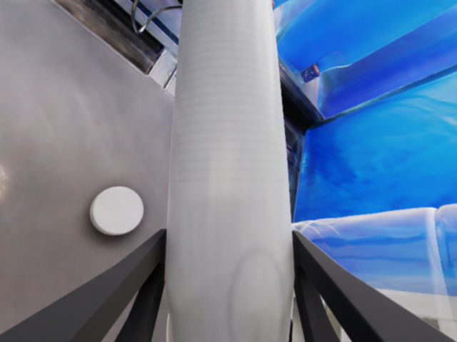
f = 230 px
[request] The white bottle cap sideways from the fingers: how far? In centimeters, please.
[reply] left: 10.1 centimetres
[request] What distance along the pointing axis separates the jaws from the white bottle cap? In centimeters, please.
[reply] 9.4 centimetres
